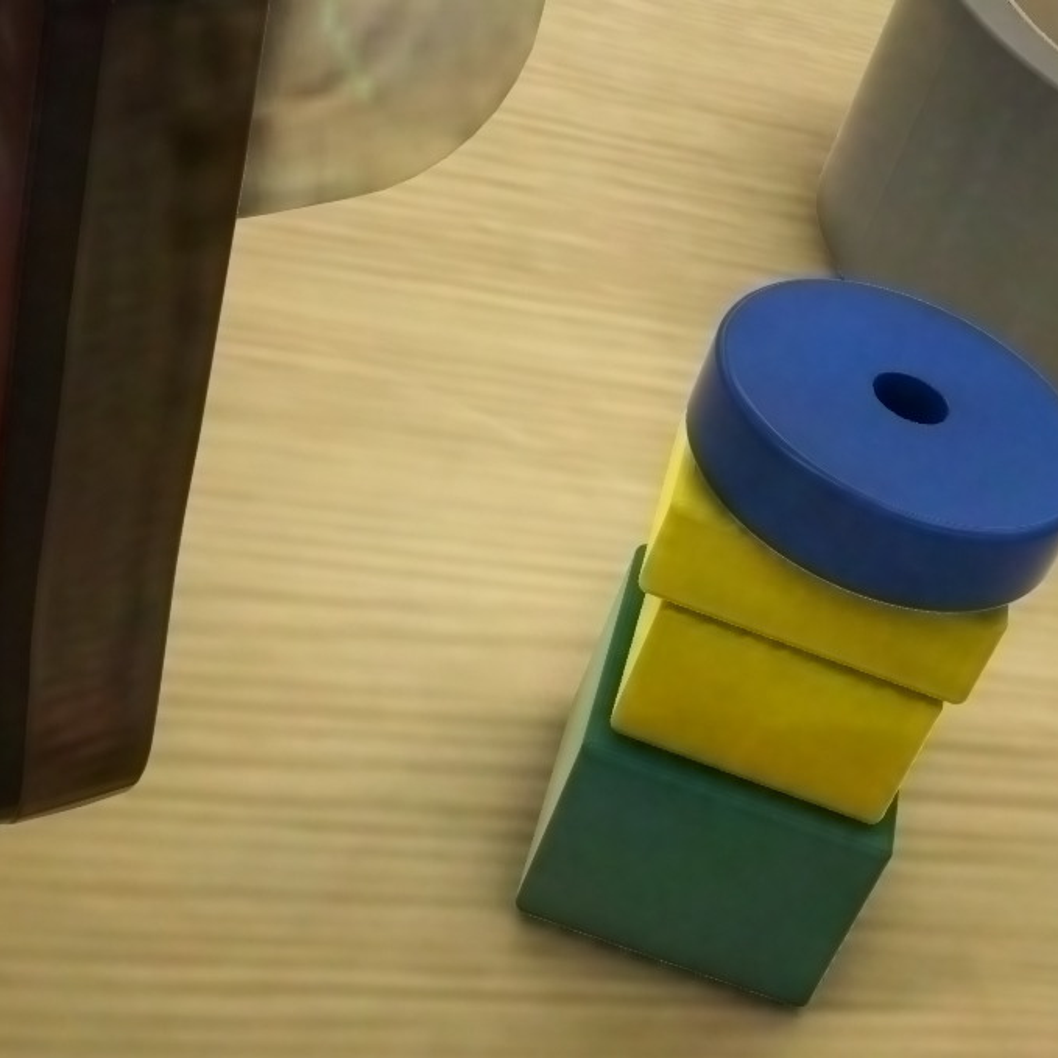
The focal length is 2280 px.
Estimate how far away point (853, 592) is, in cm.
19.7
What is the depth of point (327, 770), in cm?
23.5
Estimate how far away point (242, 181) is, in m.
0.073
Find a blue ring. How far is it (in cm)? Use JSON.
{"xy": [868, 437], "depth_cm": 19.9}
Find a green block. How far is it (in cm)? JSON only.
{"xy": [592, 857], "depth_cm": 22.3}
